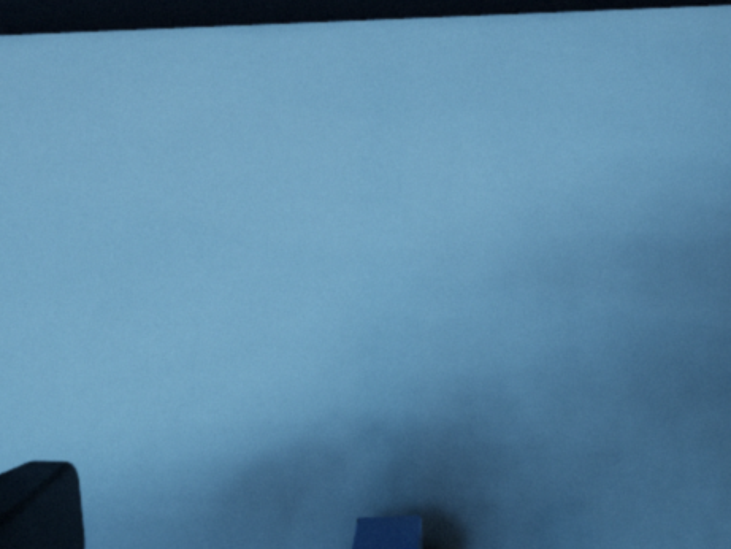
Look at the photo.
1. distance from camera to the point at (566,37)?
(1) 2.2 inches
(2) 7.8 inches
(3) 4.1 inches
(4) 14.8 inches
(2) 7.8 inches
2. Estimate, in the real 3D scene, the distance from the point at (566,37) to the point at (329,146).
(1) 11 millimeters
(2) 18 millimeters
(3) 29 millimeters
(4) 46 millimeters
(4) 46 millimeters
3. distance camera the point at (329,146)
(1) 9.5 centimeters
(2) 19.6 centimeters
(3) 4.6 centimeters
(2) 19.6 centimeters
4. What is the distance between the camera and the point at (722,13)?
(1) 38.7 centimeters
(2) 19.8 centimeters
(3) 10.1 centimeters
(2) 19.8 centimeters
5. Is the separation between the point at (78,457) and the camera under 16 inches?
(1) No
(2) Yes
(2) Yes
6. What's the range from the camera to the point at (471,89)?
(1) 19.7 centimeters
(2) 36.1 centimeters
(1) 19.7 centimeters
